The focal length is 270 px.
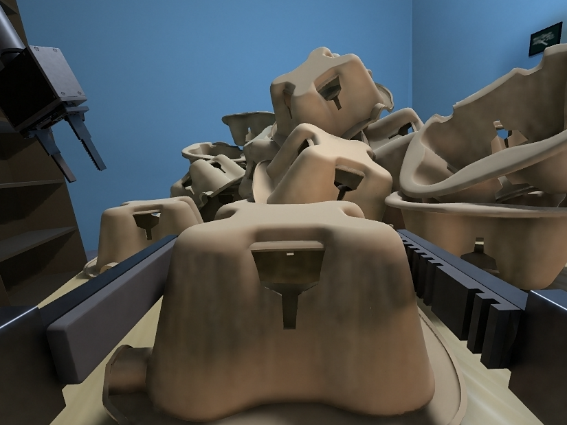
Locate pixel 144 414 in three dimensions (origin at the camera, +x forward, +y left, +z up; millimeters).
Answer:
(68, 36, -52)

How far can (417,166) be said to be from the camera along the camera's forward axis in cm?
18.1

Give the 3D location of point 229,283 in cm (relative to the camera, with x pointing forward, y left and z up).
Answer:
(6.9, 1.4, -1.8)

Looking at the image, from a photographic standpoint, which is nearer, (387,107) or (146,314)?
(146,314)

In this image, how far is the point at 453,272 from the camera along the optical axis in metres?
0.059

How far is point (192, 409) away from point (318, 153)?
0.137 metres

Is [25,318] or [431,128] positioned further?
[431,128]

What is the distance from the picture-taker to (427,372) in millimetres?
70

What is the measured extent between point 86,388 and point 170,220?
138mm

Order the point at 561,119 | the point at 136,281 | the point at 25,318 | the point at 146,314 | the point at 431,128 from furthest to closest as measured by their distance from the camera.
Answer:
1. the point at 431,128
2. the point at 561,119
3. the point at 146,314
4. the point at 136,281
5. the point at 25,318

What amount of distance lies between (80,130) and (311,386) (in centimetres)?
57.3

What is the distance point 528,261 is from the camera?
0.123 m

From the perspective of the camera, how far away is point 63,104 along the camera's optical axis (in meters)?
0.452

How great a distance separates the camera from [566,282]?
0.136 meters

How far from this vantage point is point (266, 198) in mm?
191

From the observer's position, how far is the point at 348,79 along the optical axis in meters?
0.218

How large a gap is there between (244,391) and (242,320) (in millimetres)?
19
